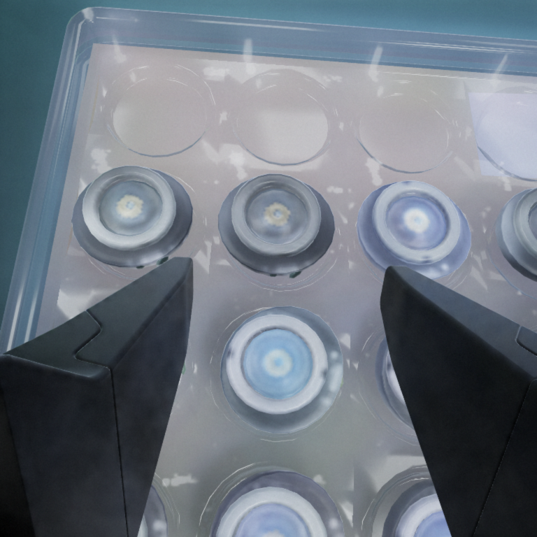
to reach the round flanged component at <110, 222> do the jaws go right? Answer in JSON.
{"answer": false}
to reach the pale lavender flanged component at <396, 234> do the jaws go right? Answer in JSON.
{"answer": true}
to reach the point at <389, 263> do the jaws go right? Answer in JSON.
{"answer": true}
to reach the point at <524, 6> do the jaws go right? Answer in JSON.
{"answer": true}
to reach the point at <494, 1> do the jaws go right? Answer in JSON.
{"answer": true}
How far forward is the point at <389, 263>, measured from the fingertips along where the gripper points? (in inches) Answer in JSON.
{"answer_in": 2}
